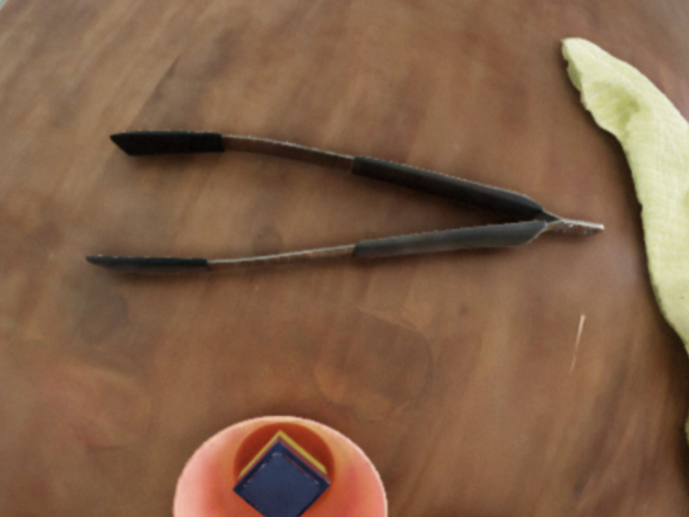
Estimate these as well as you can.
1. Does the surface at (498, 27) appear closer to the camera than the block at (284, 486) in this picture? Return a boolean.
false
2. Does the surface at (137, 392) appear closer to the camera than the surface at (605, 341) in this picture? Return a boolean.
true
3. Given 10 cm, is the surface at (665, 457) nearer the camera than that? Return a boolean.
false
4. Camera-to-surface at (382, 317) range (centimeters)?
23.7 cm or so.
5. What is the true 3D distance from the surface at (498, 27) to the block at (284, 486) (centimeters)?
36.8 cm
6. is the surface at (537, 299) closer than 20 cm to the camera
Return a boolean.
false
